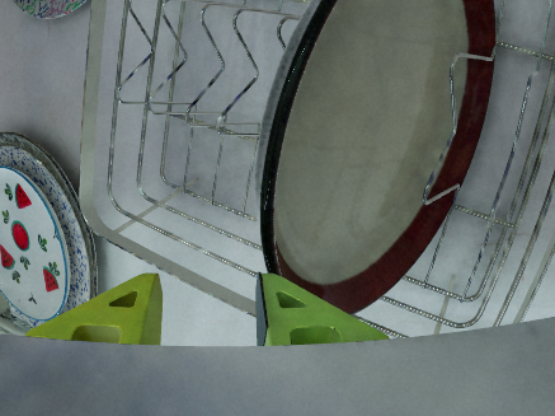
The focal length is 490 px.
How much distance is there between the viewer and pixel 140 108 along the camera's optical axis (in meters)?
0.446

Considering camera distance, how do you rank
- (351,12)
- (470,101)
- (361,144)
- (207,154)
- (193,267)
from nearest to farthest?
1. (351,12)
2. (361,144)
3. (470,101)
4. (207,154)
5. (193,267)

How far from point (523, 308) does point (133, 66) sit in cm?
38.4

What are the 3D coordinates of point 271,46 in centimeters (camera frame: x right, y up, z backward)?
(-0.4, 12.7, -36.9)

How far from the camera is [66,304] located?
56.5 cm

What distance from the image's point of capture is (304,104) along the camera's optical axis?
19.1 cm

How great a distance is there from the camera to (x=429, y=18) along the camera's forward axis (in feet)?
0.789

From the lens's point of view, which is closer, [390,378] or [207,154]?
[390,378]

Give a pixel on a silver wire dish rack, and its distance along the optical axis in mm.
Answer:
(94, 22), 297 mm

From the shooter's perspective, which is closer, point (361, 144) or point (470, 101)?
point (361, 144)

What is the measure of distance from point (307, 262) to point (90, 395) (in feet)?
0.732

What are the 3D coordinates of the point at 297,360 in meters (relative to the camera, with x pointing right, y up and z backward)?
(0.001, -0.007, -0.020)

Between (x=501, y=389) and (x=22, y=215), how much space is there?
2.042ft

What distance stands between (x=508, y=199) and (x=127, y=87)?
1.155 feet

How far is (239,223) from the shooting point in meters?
0.430

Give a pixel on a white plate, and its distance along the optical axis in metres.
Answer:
(34, 230), 0.543 metres

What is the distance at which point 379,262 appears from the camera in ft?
0.936

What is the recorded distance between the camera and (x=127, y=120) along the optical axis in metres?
0.457

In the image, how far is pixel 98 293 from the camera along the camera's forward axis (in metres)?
0.553
